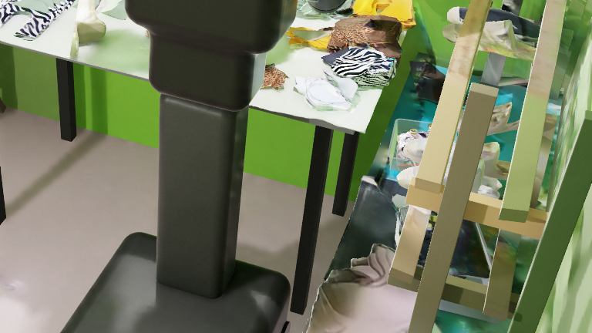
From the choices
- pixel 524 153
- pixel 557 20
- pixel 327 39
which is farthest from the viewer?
pixel 327 39

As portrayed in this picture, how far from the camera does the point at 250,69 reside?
198.1 centimetres

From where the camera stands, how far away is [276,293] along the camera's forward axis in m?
2.442

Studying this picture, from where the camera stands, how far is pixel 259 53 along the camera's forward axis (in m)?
1.926

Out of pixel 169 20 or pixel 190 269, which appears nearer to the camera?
pixel 169 20

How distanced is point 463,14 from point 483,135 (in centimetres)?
96.7

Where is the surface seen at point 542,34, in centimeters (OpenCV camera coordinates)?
(51.1, -27.4, 197.6)

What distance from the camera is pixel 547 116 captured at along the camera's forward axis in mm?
2047

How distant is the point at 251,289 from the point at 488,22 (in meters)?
0.887

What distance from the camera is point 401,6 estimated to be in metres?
2.591

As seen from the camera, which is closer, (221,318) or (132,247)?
(221,318)

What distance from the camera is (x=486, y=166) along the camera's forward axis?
1863mm

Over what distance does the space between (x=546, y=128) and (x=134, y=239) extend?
111.8 cm

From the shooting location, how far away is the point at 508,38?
2.259 metres

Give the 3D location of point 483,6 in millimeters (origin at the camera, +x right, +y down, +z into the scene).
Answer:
(405, -345, 2053)

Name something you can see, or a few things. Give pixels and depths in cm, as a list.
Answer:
- wooden shoe rack (567,210): 148.2 cm

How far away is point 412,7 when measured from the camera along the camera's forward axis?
259.7 cm

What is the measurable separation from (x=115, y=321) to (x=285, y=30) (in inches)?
33.44
